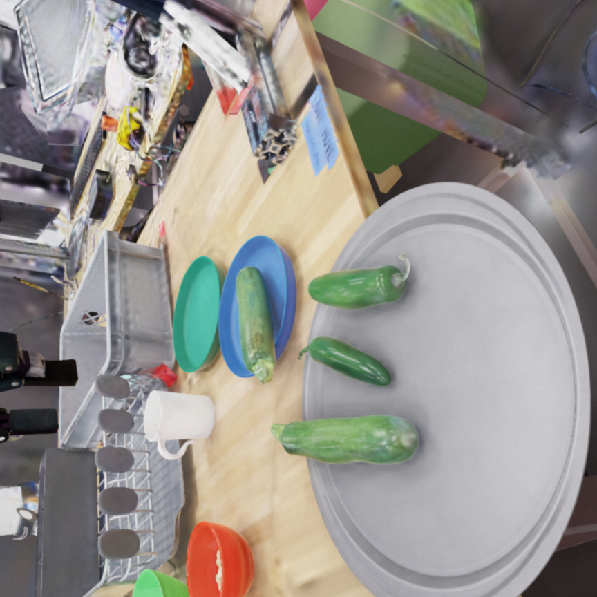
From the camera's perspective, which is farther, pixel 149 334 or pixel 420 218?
pixel 149 334

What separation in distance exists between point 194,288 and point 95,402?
0.284 m

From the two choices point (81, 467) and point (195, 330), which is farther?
point (81, 467)

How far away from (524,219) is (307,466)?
1.092 feet

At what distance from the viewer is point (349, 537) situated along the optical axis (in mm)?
511

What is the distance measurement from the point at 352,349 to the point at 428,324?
0.271ft

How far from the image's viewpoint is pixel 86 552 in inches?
40.56

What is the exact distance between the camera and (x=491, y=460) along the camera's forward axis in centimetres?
40.4

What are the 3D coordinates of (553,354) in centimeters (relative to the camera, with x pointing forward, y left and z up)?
(37.5, -17.3, -3.8)

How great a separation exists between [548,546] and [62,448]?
1.012 m

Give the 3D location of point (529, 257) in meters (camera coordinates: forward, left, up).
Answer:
(0.394, -0.163, 0.029)

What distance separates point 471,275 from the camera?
1.461 feet

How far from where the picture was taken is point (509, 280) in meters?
0.414

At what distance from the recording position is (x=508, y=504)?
386 millimetres

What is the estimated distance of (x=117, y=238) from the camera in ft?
3.462

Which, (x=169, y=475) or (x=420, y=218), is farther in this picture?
(x=169, y=475)

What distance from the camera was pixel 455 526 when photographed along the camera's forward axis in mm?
422
